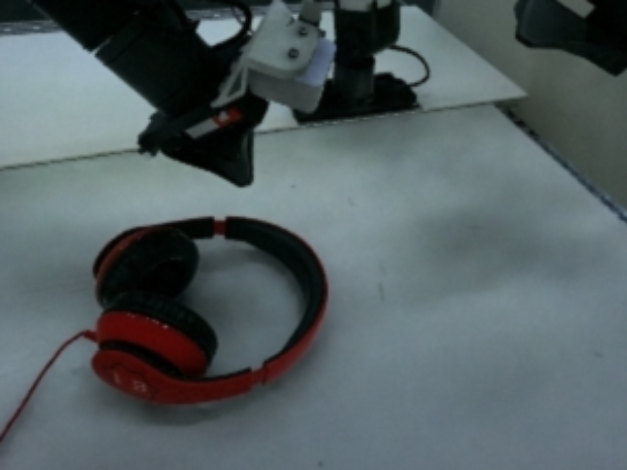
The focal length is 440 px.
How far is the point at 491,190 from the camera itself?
1.775 feet

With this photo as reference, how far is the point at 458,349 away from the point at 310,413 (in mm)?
143

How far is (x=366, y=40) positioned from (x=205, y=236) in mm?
326

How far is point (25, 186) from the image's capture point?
54.0 centimetres

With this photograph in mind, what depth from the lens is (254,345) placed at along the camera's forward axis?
0.397 metres

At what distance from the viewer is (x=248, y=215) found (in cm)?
50.8

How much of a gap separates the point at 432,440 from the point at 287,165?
0.361 metres

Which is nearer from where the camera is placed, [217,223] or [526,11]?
[526,11]

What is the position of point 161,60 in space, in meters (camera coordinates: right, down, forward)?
(-0.092, -0.108, 0.265)

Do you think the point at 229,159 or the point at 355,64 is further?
the point at 355,64

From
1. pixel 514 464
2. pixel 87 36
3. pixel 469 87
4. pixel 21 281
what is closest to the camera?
pixel 87 36

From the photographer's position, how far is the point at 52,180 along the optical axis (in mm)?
548

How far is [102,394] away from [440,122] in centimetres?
54.9

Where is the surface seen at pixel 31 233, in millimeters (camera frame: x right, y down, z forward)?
(-300, -4, 487)

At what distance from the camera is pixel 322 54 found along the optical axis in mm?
245

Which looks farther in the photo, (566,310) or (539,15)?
(566,310)

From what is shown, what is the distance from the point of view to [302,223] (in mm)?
499

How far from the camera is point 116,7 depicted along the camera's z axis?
24.3cm

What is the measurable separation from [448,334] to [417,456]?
110 millimetres

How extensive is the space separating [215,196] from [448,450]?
35.9 cm

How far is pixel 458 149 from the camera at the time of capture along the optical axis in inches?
23.68

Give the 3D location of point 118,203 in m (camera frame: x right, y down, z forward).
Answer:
(-0.226, -0.040, 0.521)

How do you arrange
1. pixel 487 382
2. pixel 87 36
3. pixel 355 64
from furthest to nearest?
pixel 355 64 → pixel 487 382 → pixel 87 36
